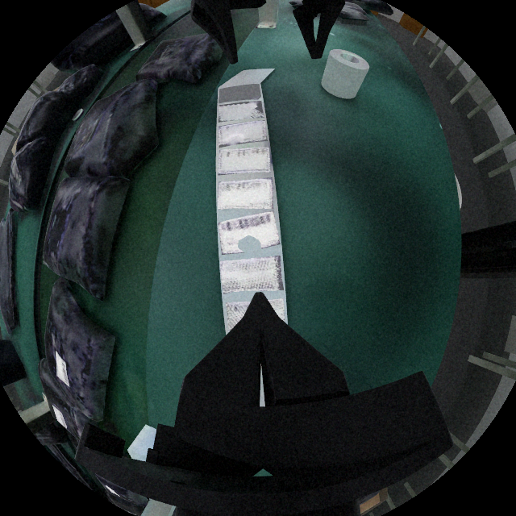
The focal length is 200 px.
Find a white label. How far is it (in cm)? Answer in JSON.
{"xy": [253, 272], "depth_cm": 18.7}
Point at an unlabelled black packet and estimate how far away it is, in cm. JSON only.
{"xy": [84, 244], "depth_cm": 18.1}
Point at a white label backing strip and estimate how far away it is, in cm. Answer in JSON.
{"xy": [254, 251], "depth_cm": 19.0}
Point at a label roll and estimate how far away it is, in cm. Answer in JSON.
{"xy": [349, 67], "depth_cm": 14.5}
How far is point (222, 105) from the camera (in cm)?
20.3
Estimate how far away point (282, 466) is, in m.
0.03
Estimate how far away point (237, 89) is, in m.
0.20
